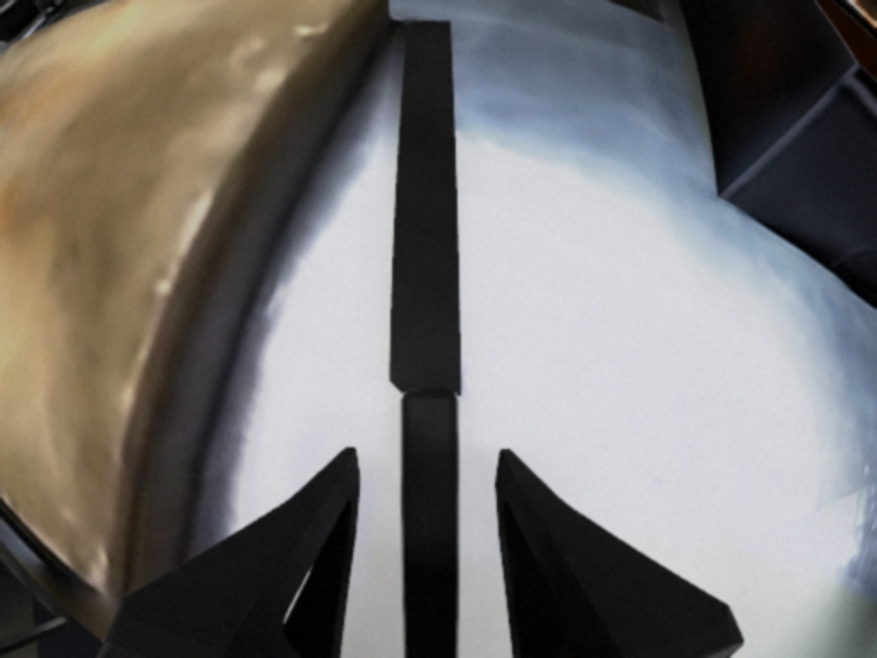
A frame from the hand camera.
sideways and vertical correction to aim the gripper at the black knife at <435, 317> (cm)?
Answer:
About 0.3 centimeters to the right and 2.6 centimeters up.
how much do we shift the wrist sideways to center the fingers on the point at <194, 275>
Give it in cm.
Answer:
6.8 centimeters to the left.
How do I get my jaws over to the point at <727, 122>? Need all three directions. Give it in cm.
Answer:
That's 15.4 centimeters to the right, 11.4 centimeters up and 9.9 centimeters forward.
